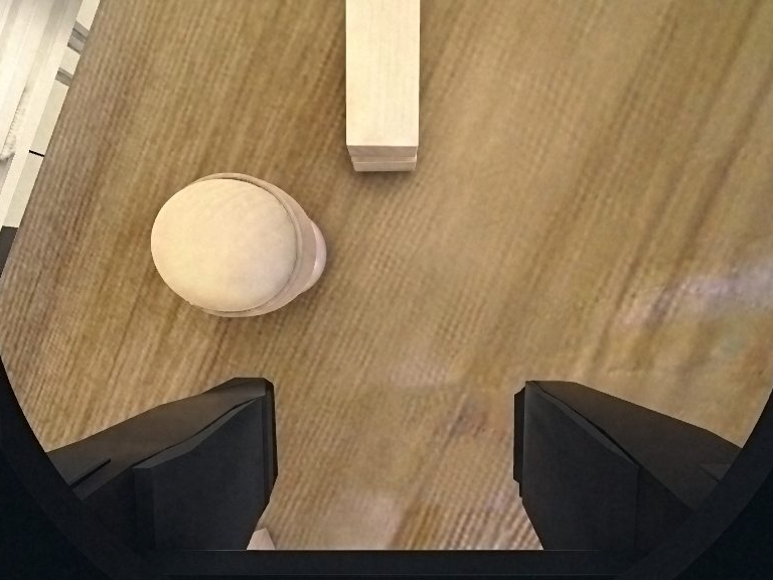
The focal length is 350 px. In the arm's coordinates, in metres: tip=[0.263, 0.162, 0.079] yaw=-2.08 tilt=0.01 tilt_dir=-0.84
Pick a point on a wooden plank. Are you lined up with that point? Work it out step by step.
Wooden plank: pixel (377, 127)
Going straight down, the gripper lands at: (393, 337)
Error right in the picture: about -0.006 m
Error up in the picture: about 0.091 m
Picture right, in the arm's axes = (cos(yaw), sin(yaw)) = (cos(-2.08), sin(-2.08)) = (-0.487, -0.873)
Picture up, in the arm's axes = (-sin(yaw), cos(yaw)) = (0.873, -0.487)
Move = error right * picture right + error up * picture up = -0.006 * (-0.487, -0.873) + 0.091 * (0.873, -0.487) = (0.082, -0.039) m
New position = tip + move = (0.263, 0.162) + (0.082, -0.039) = (0.345, 0.123) m
Distance to move = sqrt(0.082^2 + (-0.039)^2) = 0.091 m
Lined up (within 0.02 m)? 0.091 >= 0.02, so no
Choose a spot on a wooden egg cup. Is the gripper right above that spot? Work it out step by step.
Wooden egg cup: pixel (310, 239)
Going straight down, the gripper lands at: (393, 337)
Error right in the picture: about -0.029 m
Error up in the picture: about 0.044 m
Picture right, in the arm's axes = (cos(yaw), sin(yaw)) = (cos(-2.08), sin(-2.08)) = (-0.487, -0.873)
Picture up, in the arm's axes = (-sin(yaw), cos(yaw)) = (0.873, -0.487)
Move = error right * picture right + error up * picture up = -0.029 * (-0.487, -0.873) + 0.044 * (0.873, -0.487) = (0.053, 0.004) m
New position = tip + move = (0.263, 0.162) + (0.053, 0.004) = (0.316, 0.166) m
Distance to move = sqrt(0.053^2 + 0.004^2) = 0.053 m
Lined up (within 0.02 m)? 0.053 >= 0.02, so no
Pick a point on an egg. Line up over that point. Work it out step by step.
Egg: pixel (234, 228)
Going straight down, the gripper lands at: (393, 337)
Error right in the picture: about -0.044 m
Error up in the picture: about 0.045 m
Picture right, in the arm's axes = (cos(yaw), sin(yaw)) = (cos(-2.08), sin(-2.08)) = (-0.487, -0.873)
Picture up, in the arm's axes = (-sin(yaw), cos(yaw)) = (0.873, -0.487)
Move = error right * picture right + error up * picture up = -0.044 * (-0.487, -0.873) + 0.045 * (0.873, -0.487) = (0.061, 0.016) m
New position = tip + move = (0.263, 0.162) + (0.061, 0.016) = (0.324, 0.178) m
Distance to move = sqrt(0.061^2 + 0.016^2) = 0.063 m
Already lined up (within 0.02 m)? 0.063 >= 0.02, so no
